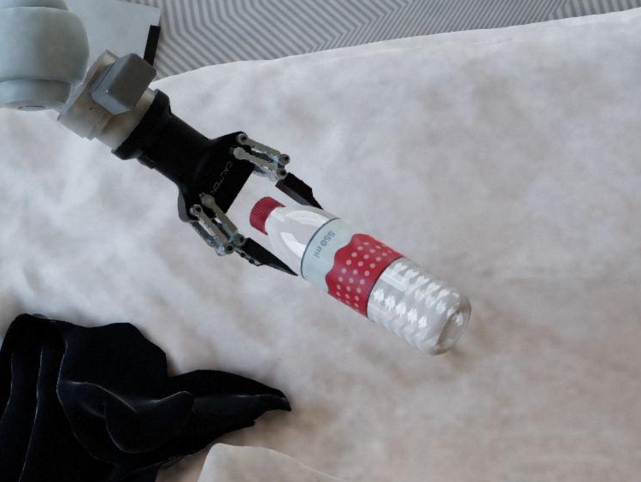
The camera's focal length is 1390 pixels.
1. Depth to the spot at pixel 308,318, please. [meters]
approximately 1.51 metres
2. What's the depth to the spot at pixel 569,235 (meters)?
approximately 1.57 metres
3. What is the depth value of the spot at pixel 202,111 (meters)?
approximately 1.59 metres
4. What's the depth of the spot at pixel 625,422 in this frame (meters)?
approximately 1.50 metres
5. I want to know how far the spot at pixel 637,363 is from the camera. [meters]
approximately 1.53 metres
